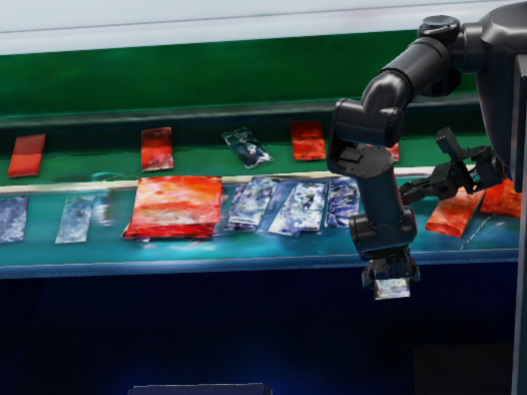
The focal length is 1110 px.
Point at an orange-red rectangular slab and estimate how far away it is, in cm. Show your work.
Location: (173, 203)
Endpoints: (135, 203), (221, 198)
Apparent span = √((221 − 135)² + (203 − 198)²) = 86 px
Real span ≈ 22.4 cm
Distance = focal length × real span ÷ apparent span = 1110 × 22.4 ÷ 86 = 289.1 cm
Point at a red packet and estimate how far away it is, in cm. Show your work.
Location: (157, 153)
Endpoints: (141, 150), (172, 148)
Apparent span = √((172 − 141)² + (150 − 148)²) = 31 px
Real span ≈ 8.7 cm
Distance = focal length × real span ÷ apparent span = 1110 × 8.7 ÷ 31 = 311.5 cm
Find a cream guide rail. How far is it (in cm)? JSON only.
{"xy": [86, 185], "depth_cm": 299.5}
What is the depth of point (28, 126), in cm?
328.8
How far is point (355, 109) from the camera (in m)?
2.049
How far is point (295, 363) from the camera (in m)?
3.387
